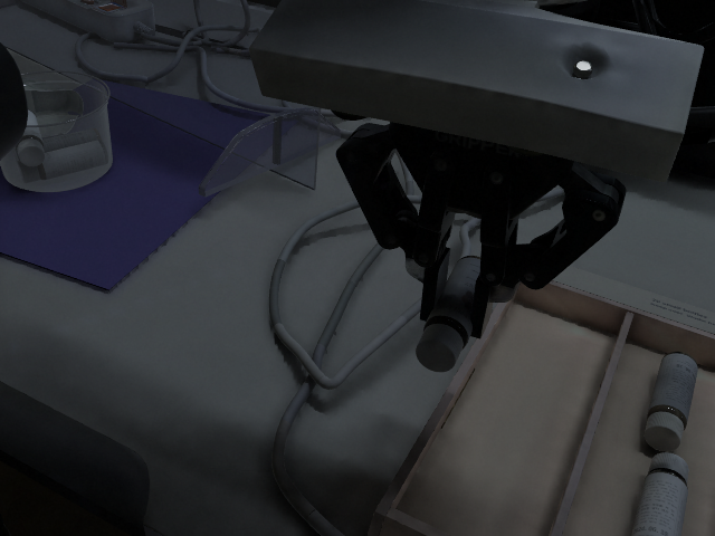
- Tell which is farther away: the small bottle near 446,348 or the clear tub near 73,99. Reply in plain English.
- The clear tub.
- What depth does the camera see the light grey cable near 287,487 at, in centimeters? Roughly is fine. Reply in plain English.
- Approximately 42 centimeters.
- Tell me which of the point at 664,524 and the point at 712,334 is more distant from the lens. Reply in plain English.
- The farther one is the point at 712,334.
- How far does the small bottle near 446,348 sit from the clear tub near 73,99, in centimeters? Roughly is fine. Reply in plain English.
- About 52 centimeters.
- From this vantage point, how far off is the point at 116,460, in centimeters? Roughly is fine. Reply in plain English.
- It's roughly 44 centimeters from the lens.
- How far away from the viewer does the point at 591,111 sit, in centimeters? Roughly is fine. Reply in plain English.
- Close to 20 centimeters.
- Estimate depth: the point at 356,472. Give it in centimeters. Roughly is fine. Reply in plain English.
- 44 centimeters from the camera.
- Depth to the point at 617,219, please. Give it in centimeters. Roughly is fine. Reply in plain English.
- Around 31 centimeters.
